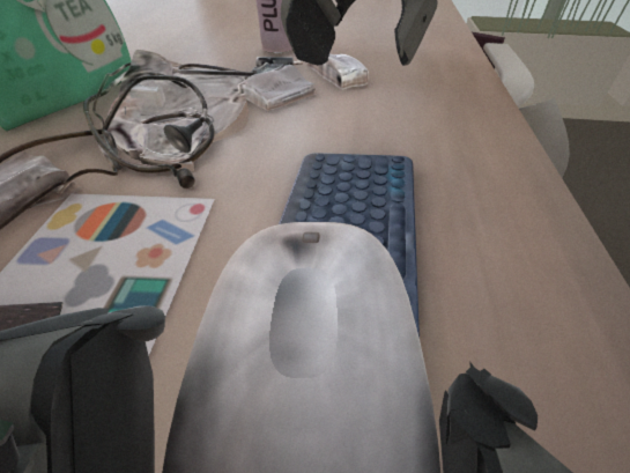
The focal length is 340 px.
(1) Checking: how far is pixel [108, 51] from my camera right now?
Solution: 557 millimeters
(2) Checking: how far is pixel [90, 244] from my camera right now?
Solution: 323 millimeters
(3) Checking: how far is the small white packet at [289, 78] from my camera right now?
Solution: 554 millimeters
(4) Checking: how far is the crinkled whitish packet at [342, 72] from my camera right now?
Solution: 557 millimeters
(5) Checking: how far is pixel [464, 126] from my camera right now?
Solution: 477 millimeters
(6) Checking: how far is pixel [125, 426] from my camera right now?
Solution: 68 millimeters
